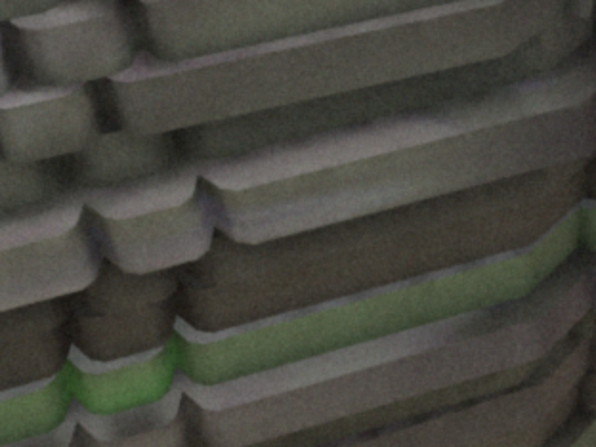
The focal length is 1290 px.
Are the camera and the surface at (277, 256) separated by more than 600 millimetres?
no

How far into the scene is the flattened cardboard boxes at (377, 52), counting from the camera?
359 millimetres

Find the depth of the surface at (300, 159).
370 millimetres

How far from the camera would you say the surface at (327, 270) is?
392 millimetres

